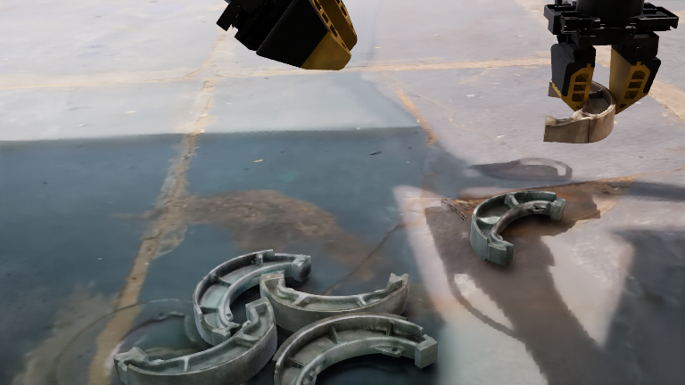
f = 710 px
Between the grey brake shoe @ <341, 339> and the point at <402, 104>, which is at greater depth?
a: the point at <402, 104>
b: the grey brake shoe @ <341, 339>

a

I'd like the distance from the camera to the brown brake shoe @ <565, 131>.
a: 116.9 centimeters
b: 62.7 centimeters

b

Range to the point at <168, 58>?
a: 441.0 centimeters
b: 235.5 centimeters
c: 125.8 centimeters
d: 825.6 centimeters

c

